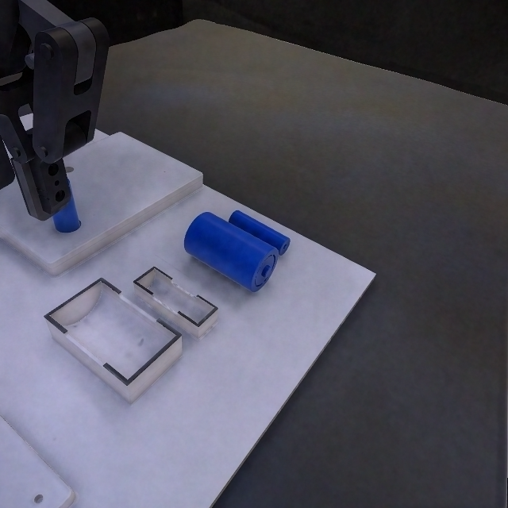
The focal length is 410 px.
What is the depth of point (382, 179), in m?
0.418
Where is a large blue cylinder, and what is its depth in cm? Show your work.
Location: (246, 269)
Endpoints: (188, 227), (271, 274)
Apparent size = sqrt((271 - 188)^2 + (274 - 227)^2) = 95 px
True size: about 6.4 cm
Distance = focal length * true size / apparent size = 410 * 6.4 / 95 = 27.6 cm
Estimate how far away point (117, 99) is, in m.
0.490
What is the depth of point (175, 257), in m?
0.295
